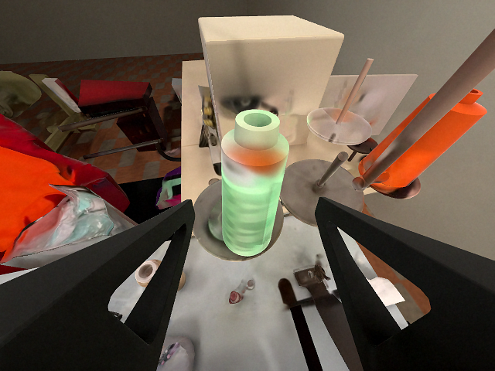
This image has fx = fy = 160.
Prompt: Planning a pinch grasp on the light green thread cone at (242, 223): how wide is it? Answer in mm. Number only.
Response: 38

